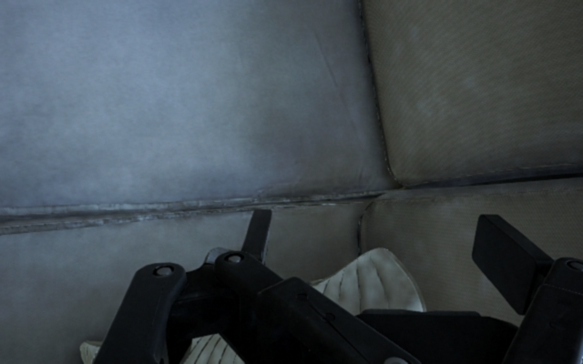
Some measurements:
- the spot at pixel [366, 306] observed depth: 177 mm
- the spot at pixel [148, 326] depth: 84 mm
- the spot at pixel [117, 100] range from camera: 337 mm
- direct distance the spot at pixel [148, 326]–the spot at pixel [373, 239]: 350 mm
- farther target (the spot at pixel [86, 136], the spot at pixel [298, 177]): The spot at pixel [298, 177]
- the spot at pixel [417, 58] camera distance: 363 mm
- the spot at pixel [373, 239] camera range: 412 mm
